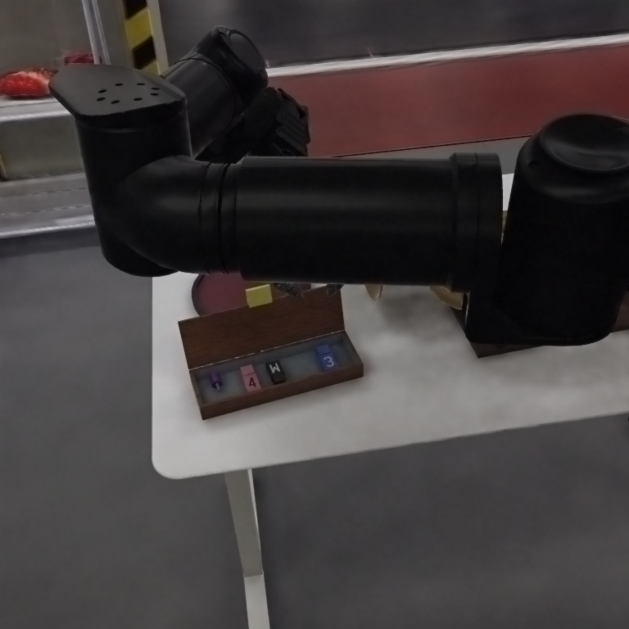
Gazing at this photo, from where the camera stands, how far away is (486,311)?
1.725 feet

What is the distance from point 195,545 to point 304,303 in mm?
936

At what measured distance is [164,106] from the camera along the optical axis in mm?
523

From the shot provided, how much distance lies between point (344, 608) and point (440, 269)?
54.04 inches

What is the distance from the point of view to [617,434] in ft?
6.697

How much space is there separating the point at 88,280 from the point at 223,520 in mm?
1089

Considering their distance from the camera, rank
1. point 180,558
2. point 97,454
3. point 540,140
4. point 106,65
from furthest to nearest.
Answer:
point 97,454 → point 180,558 → point 106,65 → point 540,140

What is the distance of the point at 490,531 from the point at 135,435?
93.6cm

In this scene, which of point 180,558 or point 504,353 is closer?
point 504,353

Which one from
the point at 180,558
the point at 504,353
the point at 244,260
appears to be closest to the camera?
the point at 244,260

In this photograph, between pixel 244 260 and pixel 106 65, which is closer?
pixel 244 260

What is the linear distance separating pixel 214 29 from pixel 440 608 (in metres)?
1.351

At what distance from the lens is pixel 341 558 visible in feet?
5.910

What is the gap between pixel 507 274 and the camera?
53.7 cm

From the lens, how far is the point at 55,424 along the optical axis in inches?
84.52

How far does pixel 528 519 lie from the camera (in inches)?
73.16

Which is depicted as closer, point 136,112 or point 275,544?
point 136,112

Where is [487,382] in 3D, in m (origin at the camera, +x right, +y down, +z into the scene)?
(0.243, 0.096, 1.116)

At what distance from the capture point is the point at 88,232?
9.337 ft

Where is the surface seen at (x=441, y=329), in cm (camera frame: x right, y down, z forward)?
(19.1, 2.3, 120.2)

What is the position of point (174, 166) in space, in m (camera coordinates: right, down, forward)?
(-0.093, -0.098, 0.526)

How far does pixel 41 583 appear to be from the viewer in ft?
5.852

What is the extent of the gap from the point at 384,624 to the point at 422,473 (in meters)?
0.410
